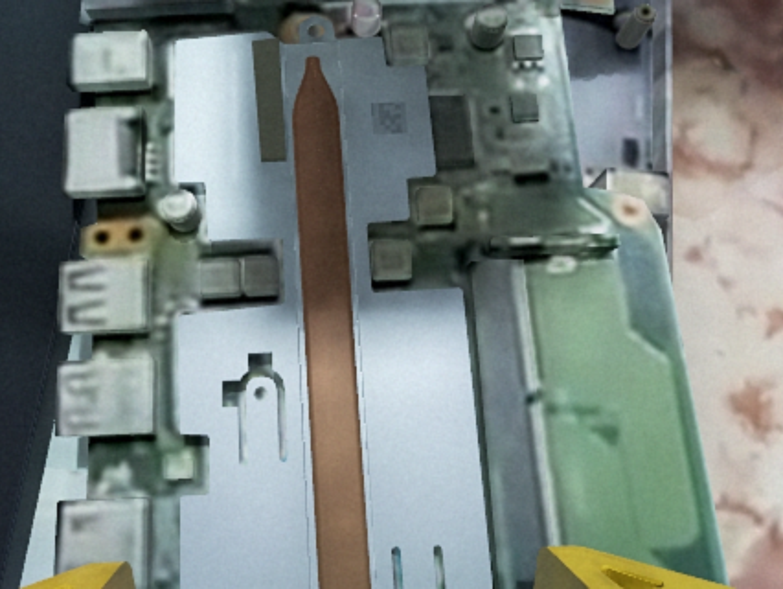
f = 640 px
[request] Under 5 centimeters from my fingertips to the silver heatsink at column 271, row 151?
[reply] no
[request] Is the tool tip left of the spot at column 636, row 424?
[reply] yes
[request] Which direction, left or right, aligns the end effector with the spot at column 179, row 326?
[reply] left
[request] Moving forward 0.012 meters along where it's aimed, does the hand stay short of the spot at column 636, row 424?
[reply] yes
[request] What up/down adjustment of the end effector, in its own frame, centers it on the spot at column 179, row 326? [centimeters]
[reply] 2.6 centimeters up
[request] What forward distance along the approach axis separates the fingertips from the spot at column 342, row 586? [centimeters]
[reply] about 0.6 centimeters
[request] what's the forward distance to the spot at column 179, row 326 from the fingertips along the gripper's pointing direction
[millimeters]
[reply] about 32 millimeters
